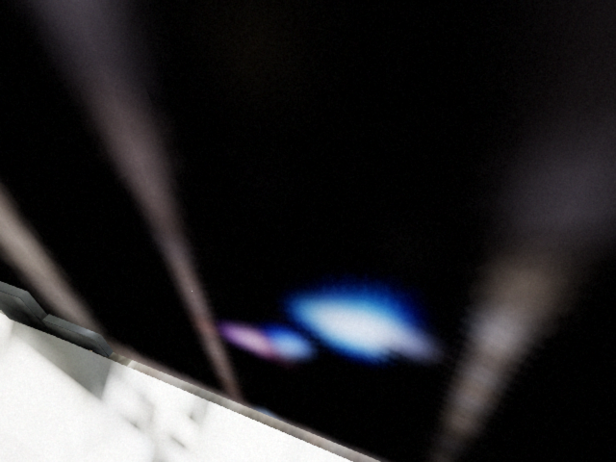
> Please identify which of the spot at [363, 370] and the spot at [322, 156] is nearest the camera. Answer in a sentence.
In this photo, of the spot at [363, 370] and the spot at [322, 156], the one closer to the camera is the spot at [322, 156].
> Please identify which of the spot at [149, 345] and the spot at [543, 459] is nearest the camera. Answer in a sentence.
In this photo, of the spot at [149, 345] and the spot at [543, 459], the one closer to the camera is the spot at [543, 459].
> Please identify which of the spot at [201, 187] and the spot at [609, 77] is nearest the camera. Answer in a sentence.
In this photo, of the spot at [201, 187] and the spot at [609, 77], the one closer to the camera is the spot at [609, 77].
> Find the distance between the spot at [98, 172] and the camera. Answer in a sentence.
The range from the camera to the spot at [98, 172] is 4.0 ft.
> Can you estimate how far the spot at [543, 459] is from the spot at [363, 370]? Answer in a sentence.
distance from the spot at [363, 370] to the spot at [543, 459] is roughly 2.3 ft
